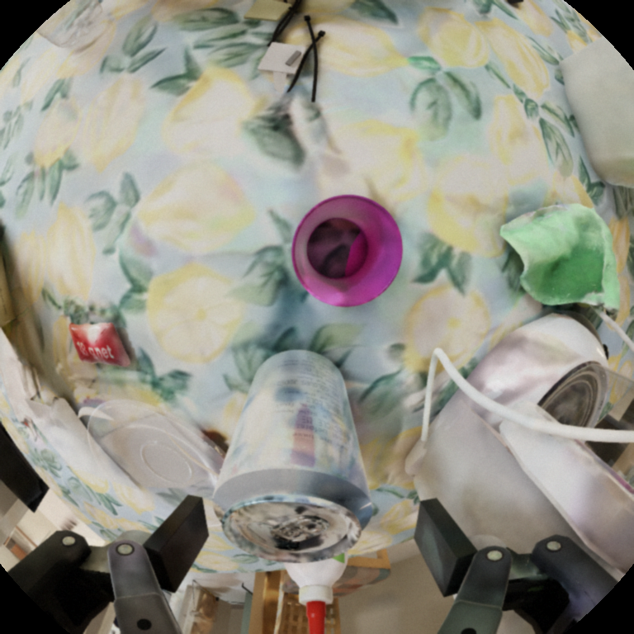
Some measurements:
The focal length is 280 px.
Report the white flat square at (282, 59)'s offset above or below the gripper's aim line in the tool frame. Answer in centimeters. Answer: up 26.0
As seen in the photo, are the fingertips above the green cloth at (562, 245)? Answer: no
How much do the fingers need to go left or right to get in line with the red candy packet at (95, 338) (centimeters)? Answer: left 17.5
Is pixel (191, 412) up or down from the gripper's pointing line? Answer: up
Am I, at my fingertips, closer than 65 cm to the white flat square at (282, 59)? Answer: yes
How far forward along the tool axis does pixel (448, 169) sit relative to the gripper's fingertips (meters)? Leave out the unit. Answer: 0.042
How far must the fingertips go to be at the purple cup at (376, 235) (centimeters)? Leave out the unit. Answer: 14.4
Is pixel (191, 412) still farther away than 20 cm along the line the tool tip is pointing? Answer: no
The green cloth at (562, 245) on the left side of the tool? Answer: no
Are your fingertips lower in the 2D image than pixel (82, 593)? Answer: no
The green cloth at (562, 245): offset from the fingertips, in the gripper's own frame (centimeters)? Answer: right 18.8, up 14.1, forward 3.4
